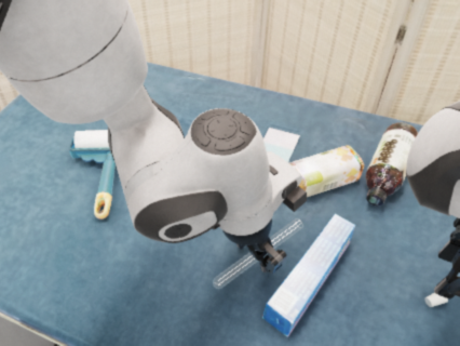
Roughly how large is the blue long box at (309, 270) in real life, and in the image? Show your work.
Actual size ≈ 21.6 cm
Edges: (273, 326), (344, 219)
Size in the image = √((344 − 273)² + (326 − 219)²) = 128 px
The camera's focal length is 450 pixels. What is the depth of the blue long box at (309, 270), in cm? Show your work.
Distance = focal length × actual size / size in the image = 450 × 21.6 / 128 = 75.9 cm
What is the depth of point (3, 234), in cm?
83.6
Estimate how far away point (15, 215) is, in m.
0.864
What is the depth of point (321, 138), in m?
0.956
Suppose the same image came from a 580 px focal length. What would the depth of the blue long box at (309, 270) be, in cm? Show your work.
Distance = focal length × actual size / size in the image = 580 × 21.6 / 128 = 97.9 cm
